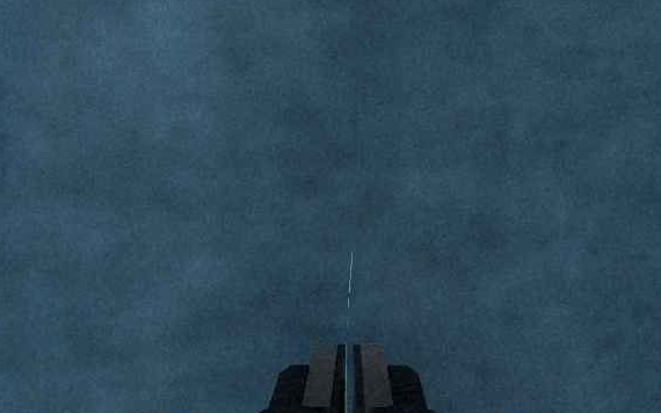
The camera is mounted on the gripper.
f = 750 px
(1) Which of the spot at (338, 361) and the spot at (317, 403) is the camera farther from?
[A] the spot at (338, 361) [B] the spot at (317, 403)
Solution: [A]
(2) i need the depth for the spot at (416, 398)
[A] 0.145 m [B] 0.261 m [C] 0.470 m
Solution: [A]
(3) Give the 3D distance separating the spot at (402, 382) and the spot at (329, 359).
[A] 0.016 m [B] 0.034 m
Solution: [A]
